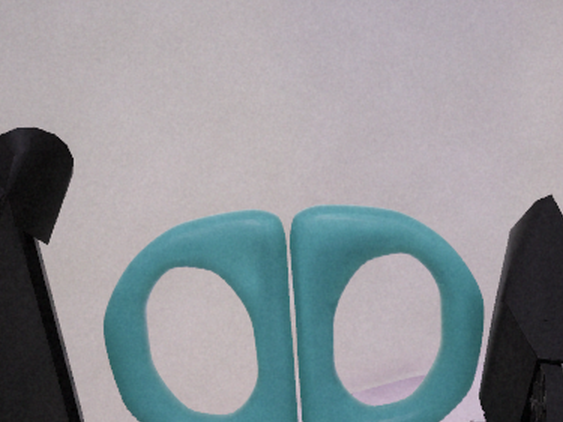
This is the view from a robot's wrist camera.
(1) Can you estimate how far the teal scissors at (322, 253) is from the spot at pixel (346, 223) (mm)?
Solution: About 5 mm.
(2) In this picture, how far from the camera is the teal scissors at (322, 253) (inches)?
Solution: About 5.1 in.
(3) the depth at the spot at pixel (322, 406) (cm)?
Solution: About 13.2 cm.
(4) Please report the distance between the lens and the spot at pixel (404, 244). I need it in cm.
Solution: About 12.9 cm.
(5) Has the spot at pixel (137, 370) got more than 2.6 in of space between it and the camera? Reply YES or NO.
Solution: YES.
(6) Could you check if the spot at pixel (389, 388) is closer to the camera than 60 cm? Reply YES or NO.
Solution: YES.
